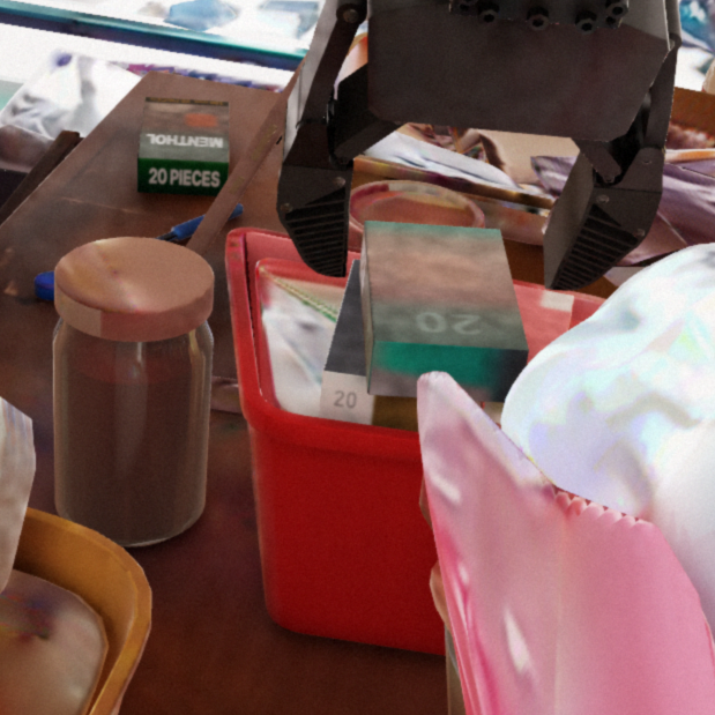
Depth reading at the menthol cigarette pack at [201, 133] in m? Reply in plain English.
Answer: The depth is 0.96 m.
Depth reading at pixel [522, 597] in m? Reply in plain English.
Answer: The depth is 0.33 m.
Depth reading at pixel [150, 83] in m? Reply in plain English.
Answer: The depth is 1.08 m.
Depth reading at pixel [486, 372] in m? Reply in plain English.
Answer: The depth is 0.52 m.
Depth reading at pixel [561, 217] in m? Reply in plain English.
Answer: The depth is 0.52 m.
